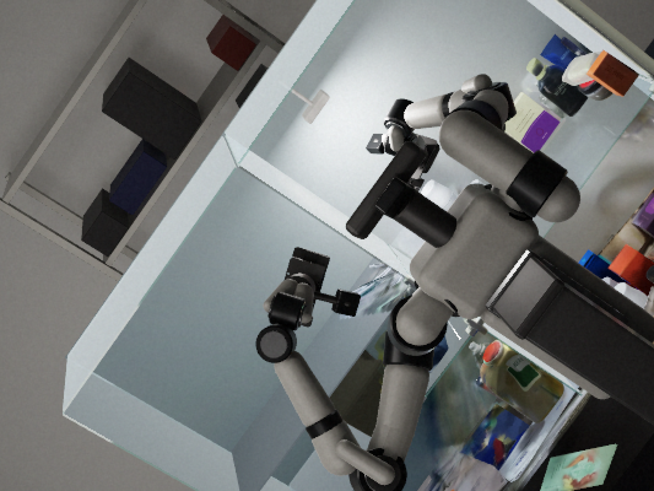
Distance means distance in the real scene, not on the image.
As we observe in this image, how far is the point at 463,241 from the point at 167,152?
2.571m

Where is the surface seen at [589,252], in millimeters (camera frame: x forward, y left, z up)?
(2522, -532, -14)

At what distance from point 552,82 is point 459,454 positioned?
90.0cm

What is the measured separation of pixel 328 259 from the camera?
2261 millimetres

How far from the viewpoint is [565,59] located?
2.736 metres

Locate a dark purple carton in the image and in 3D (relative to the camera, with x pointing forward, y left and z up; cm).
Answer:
(646, 220), at (249.7, -64.1, 5.1)

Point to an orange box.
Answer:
[617,75]

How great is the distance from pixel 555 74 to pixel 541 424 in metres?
0.767

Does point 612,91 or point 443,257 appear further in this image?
point 612,91

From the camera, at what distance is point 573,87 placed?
273.7 centimetres

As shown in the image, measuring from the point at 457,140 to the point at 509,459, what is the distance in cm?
100.5

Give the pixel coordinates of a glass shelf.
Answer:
(579, 155)

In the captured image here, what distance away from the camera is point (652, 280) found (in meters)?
2.346

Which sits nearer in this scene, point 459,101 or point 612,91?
point 459,101

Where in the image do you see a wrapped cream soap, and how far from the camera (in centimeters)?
[584, 61], 263.4 centimeters

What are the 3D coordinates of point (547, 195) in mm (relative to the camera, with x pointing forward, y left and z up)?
(1984, -352, 79)

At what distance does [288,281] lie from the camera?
2189 mm

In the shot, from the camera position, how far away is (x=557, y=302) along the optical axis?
1.912m

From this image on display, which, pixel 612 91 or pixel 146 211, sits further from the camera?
pixel 146 211

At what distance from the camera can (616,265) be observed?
97.45 inches

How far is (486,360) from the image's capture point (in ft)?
8.853
